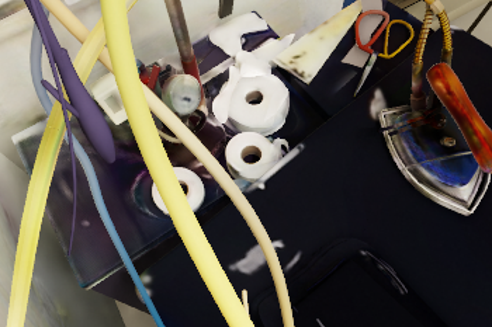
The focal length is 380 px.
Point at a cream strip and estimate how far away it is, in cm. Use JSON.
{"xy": [335, 28], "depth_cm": 77.3}
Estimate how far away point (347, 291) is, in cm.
52.1
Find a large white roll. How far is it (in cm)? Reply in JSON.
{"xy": [269, 110], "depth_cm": 70.6}
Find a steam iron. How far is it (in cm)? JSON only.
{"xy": [461, 171], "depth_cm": 56.1}
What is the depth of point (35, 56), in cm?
33.3
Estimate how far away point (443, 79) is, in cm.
54.3
